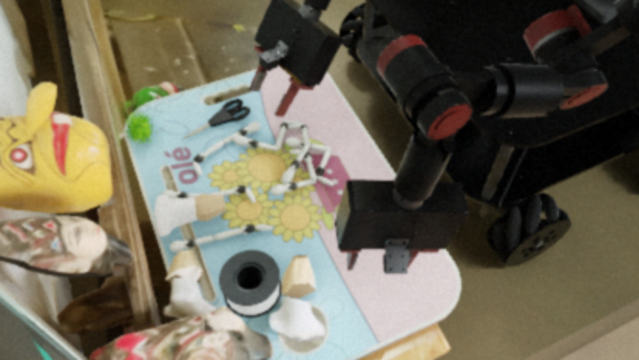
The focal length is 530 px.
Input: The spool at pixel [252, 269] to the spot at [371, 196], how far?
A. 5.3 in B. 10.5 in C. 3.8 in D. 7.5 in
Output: B. 10.5 in
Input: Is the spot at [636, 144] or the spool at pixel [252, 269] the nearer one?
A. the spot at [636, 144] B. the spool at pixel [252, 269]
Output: B. the spool at pixel [252, 269]
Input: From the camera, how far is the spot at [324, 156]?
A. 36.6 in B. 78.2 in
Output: A. 36.6 in
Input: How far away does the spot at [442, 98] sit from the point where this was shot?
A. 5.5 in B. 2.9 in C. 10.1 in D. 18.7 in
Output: D. 18.7 in
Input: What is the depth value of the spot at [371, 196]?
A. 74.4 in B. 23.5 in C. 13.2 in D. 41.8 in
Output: B. 23.5 in
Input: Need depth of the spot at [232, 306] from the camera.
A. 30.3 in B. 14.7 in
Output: A. 30.3 in
